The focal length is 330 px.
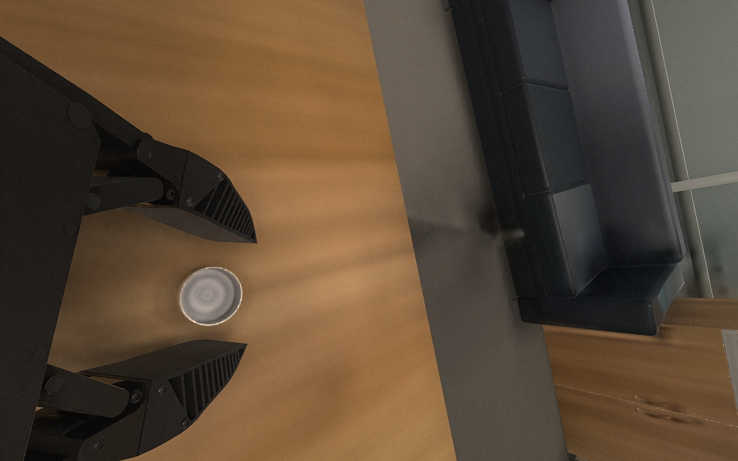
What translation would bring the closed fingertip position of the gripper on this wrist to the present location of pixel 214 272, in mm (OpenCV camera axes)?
(-16, -8, 13)

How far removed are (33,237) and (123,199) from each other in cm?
3.6

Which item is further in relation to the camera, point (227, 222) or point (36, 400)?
point (227, 222)

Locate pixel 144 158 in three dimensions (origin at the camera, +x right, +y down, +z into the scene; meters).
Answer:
(-0.069, -0.022, 0.101)

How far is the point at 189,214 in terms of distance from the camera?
0.407ft

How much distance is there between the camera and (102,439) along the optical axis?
88 millimetres

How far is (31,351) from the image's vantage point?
6.1cm

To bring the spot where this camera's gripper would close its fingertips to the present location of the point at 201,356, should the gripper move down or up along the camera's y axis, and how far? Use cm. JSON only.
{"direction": "down", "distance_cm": 2.0}

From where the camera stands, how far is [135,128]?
10.0 centimetres

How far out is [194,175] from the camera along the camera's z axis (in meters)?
0.123

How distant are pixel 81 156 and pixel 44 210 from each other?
13 mm

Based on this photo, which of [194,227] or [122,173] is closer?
[122,173]

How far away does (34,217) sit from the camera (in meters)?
0.060

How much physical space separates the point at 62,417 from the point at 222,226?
7.8cm

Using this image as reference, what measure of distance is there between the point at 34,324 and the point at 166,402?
65 mm

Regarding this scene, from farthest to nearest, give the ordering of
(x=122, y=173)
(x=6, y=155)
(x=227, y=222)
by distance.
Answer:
(x=227, y=222) → (x=122, y=173) → (x=6, y=155)

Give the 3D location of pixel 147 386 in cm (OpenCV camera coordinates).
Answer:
(-7.0, 4.9, 10.3)

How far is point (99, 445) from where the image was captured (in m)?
0.087

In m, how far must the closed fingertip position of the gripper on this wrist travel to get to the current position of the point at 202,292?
0.022

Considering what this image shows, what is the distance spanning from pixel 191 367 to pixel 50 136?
92 mm

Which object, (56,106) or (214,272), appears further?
(214,272)

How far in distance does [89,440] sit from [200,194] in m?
0.081

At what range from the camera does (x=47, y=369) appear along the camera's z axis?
7.4 centimetres

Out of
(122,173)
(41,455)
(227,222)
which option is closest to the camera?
(41,455)

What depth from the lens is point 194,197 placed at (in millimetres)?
124

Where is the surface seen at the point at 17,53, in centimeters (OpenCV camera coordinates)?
(-7.5, -3.8, 7.0)
